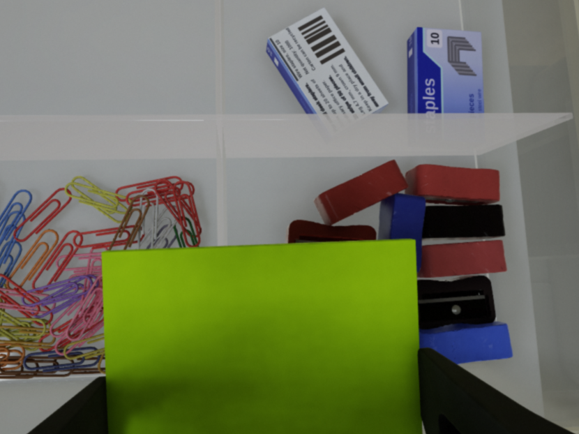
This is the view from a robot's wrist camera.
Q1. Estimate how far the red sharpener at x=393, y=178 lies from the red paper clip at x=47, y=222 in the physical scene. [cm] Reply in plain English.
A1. The direct distance between the red paper clip at x=47, y=222 and the red sharpener at x=393, y=178 works out to 14.0cm.

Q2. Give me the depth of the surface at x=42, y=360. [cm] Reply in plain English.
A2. The distance from the camera to the surface at x=42, y=360 is 16.8cm.

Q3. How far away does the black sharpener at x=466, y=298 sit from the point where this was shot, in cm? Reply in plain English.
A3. The estimated depth of the black sharpener at x=466, y=298 from the camera is 18.1cm.

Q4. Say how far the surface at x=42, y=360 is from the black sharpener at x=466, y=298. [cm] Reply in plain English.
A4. A string stretched from the surface at x=42, y=360 to the black sharpener at x=466, y=298 would measure 16.7cm.

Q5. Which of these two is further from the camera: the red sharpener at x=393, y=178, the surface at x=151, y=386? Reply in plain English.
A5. Looking at the red sharpener at x=393, y=178 and the surface at x=151, y=386, the one further back is the red sharpener at x=393, y=178.

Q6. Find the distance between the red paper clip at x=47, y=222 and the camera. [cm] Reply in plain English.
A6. The red paper clip at x=47, y=222 sits 17.5cm from the camera.

